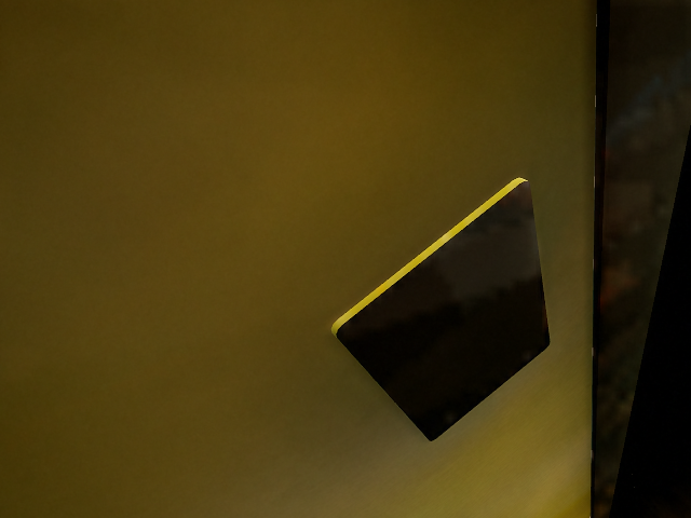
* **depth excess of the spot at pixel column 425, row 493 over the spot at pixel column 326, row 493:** 7.0 centimetres
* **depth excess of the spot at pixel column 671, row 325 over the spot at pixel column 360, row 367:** 11.1 centimetres
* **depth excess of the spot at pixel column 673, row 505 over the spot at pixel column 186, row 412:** 37.0 centimetres
